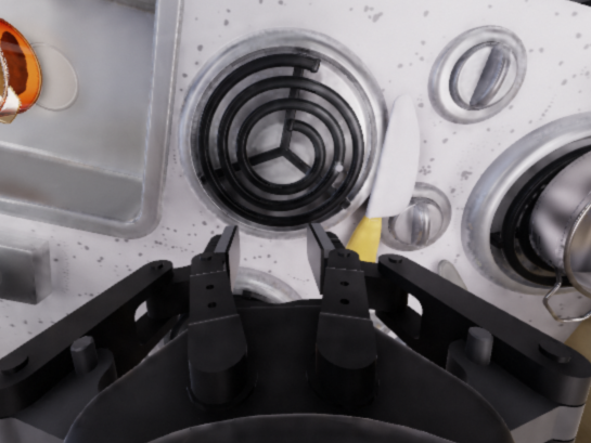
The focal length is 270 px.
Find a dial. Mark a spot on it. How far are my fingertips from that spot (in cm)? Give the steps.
Where the fingertips would meet: at (273, 244), depth ≈ 15.3 cm
Dial: at (489, 77), depth ≈ 14.8 cm
Forward = object depth - fingertip depth = 14.8 - 15.3 = -0.5 cm
Right of the fingertips ≈ 11.6 cm
Down from the fingertips ≈ -9.1 cm
Straight-line distance = sqrt(forward^2 + right^2 + down^2) = sqrt((-0.5)^2 + 11.6^2 + (-9.1)^2) = 14.8 cm
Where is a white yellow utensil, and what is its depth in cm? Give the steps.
Location: (392, 177)
Edge pixels: (375, 174), (414, 187)
Apparent size = sqrt((414 - 375)^2 + (187 - 174)^2) = 41 px
True size ≈ 2.7 cm
Depth = focal length * true size / apparent size = 270 * 2.7 / 41 = 17.8 cm
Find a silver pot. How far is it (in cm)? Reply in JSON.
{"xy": [574, 242], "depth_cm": 17.6}
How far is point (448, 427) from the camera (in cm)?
4.8
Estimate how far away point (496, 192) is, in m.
0.177
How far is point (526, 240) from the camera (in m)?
0.181
